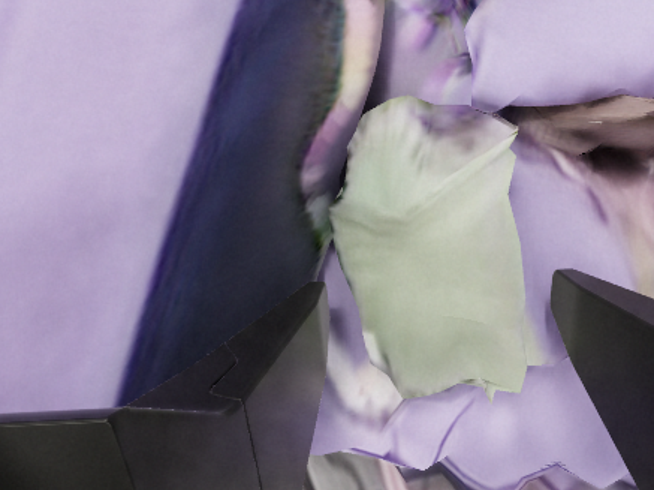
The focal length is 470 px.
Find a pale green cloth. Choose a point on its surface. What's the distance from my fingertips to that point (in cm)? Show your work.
Where the fingertips would meet: pixel (439, 296), depth ≈ 11.1 cm
Pale green cloth: pixel (442, 286), depth ≈ 10.9 cm
Forward = object depth - fingertip depth = 10.9 - 11.1 = -0.2 cm
Right of the fingertips ≈ 0.0 cm
Down from the fingertips ≈ -0.3 cm
Distance = √(forward² + right² + down²) = √((-0.2)² + 0.0² + (-0.3)²) = 0.4 cm
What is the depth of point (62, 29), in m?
0.073
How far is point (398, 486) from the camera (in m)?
0.133
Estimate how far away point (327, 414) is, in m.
0.115
